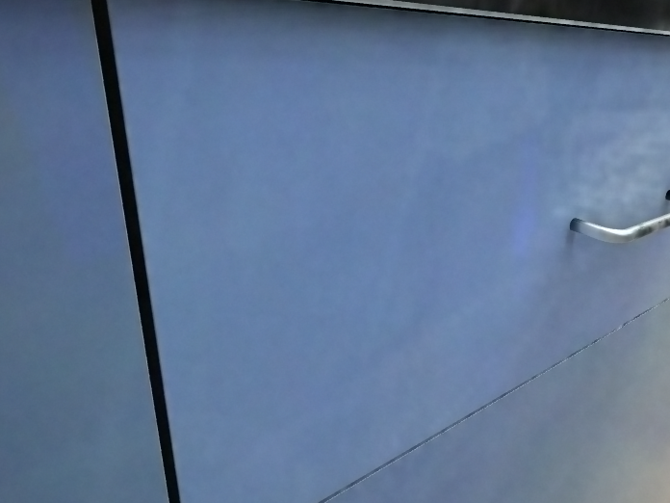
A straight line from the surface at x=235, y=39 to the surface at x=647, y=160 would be 0.234 metres long.
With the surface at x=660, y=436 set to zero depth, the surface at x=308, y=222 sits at -0.261 metres.
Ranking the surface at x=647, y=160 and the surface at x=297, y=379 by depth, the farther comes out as the surface at x=647, y=160.
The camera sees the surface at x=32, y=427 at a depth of 0.143 metres.
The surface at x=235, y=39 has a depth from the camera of 0.137 metres.
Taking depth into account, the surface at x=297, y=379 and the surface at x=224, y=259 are 0.051 metres apart.
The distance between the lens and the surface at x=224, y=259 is 0.155 metres.
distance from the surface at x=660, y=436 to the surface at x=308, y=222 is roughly 0.425 metres
